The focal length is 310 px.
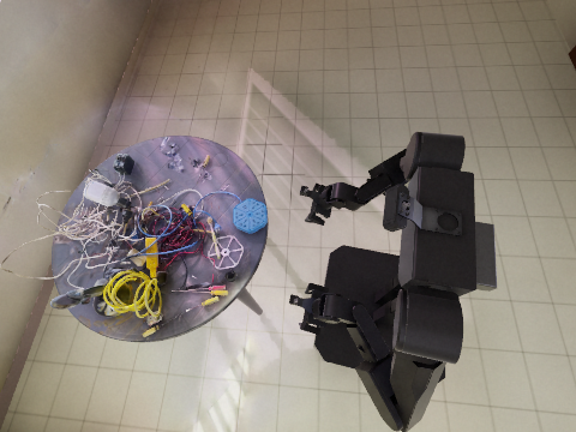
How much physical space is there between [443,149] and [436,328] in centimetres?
39.5

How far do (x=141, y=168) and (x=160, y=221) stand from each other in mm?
316

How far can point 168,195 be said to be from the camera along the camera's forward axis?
137.2 cm

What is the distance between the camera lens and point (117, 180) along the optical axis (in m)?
1.419

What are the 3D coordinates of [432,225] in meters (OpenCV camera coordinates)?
(0.290, 0.018, 0.642)

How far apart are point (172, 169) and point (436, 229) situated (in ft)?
3.892

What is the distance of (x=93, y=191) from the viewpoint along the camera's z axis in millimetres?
1229

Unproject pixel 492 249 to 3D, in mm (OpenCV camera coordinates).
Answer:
(467, 75, 738)

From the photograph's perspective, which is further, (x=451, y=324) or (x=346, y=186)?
(x=346, y=186)

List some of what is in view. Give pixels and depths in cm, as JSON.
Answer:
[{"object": "yellow extension cord coil", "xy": [112, 275], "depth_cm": 116.1}, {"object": "blue octagonal power strip", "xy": [255, 213], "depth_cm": 127.8}]

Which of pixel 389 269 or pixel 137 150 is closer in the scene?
pixel 137 150

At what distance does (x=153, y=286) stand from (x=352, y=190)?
2.789 feet

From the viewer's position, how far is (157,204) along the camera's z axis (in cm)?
135.4

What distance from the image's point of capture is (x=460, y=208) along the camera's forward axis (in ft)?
2.159

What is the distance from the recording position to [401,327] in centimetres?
58.0

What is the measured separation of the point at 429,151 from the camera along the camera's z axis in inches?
28.62

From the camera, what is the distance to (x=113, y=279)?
1.115m

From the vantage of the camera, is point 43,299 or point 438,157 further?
point 43,299
